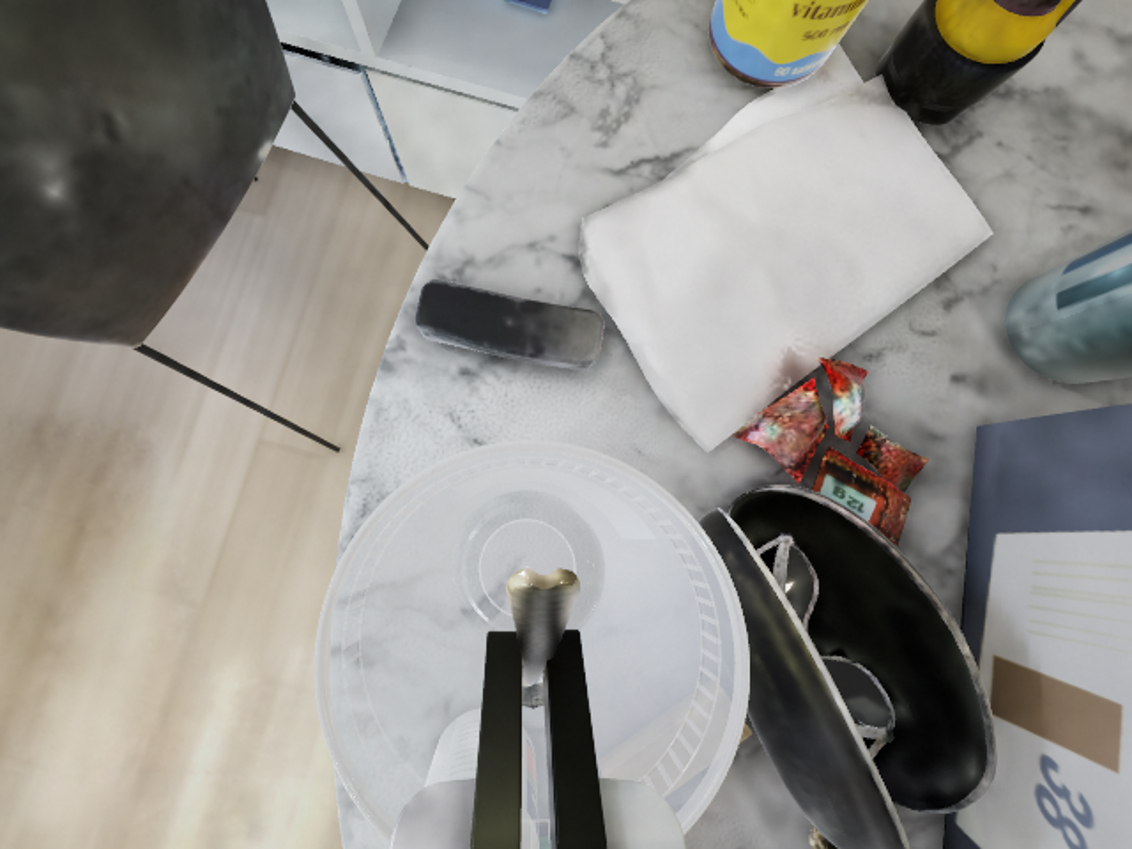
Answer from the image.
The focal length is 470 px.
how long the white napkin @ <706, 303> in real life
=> The longest side of the white napkin @ <706, 303> is approximately 22.7 centimetres.
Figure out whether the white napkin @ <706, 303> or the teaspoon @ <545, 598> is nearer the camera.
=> In this photo, of the teaspoon @ <545, 598> and the white napkin @ <706, 303>, the one closer to the camera is the teaspoon.
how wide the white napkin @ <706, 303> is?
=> The white napkin @ <706, 303> is roughly 15.1 centimetres across.
